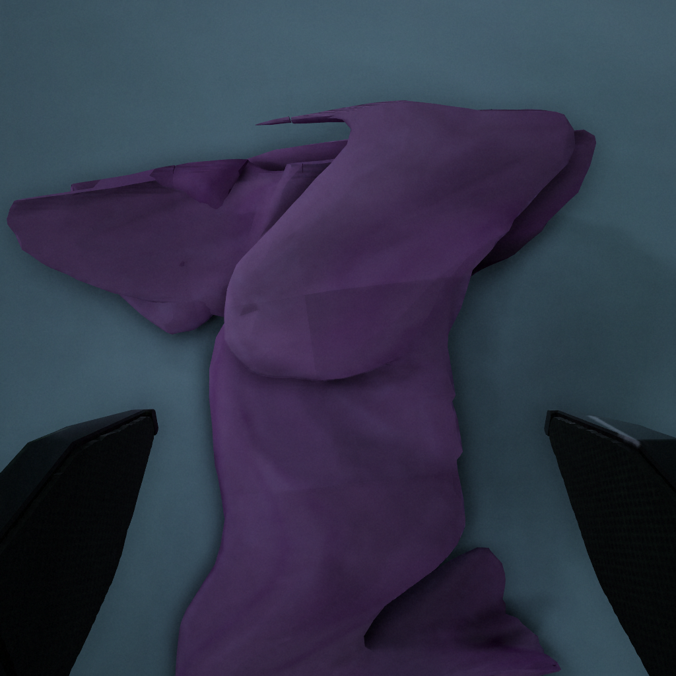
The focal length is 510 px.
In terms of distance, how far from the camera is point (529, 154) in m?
0.122

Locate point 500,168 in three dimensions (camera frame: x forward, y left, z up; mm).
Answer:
(120, -38, 40)

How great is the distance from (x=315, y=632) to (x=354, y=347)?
0.069m

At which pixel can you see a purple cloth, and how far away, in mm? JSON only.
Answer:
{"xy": [301, 255], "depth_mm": 113}

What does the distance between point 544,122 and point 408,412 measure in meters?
0.080

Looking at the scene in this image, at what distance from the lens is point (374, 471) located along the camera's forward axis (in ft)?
0.412

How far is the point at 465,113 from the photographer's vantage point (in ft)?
0.406

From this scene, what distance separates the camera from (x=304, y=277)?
0.115 meters

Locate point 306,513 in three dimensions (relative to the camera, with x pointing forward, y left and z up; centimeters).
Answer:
(12.8, 0.8, -4.4)

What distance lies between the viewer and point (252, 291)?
11.6 cm

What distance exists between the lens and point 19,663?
62 millimetres

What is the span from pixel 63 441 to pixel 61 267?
0.078m

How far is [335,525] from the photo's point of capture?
126mm

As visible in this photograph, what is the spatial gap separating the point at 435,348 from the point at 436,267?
0.018m

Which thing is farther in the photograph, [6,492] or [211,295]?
[211,295]

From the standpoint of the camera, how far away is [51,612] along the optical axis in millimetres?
68

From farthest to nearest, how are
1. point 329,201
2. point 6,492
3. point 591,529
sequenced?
point 329,201
point 591,529
point 6,492

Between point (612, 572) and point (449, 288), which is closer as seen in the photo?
point (612, 572)
